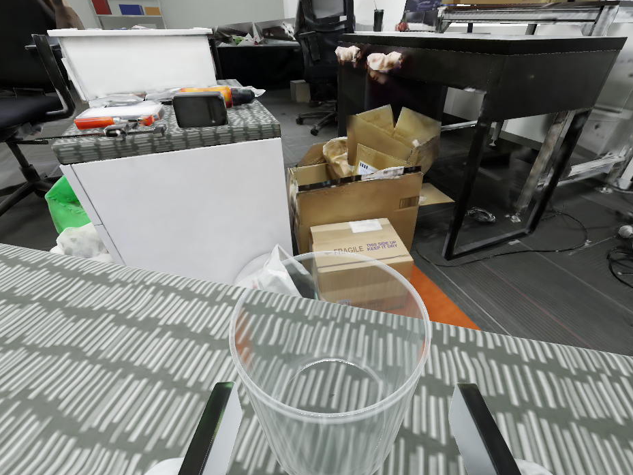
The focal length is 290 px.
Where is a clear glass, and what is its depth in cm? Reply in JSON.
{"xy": [317, 343], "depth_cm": 19.3}
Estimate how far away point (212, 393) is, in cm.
10.6
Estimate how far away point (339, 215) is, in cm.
102.3
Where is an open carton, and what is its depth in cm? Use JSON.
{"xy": [355, 191], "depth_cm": 98.4}
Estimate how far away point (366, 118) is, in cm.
111.1
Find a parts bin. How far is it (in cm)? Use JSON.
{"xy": [95, 60], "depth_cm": 85.2}
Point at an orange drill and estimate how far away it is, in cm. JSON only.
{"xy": [201, 101], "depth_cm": 67.0}
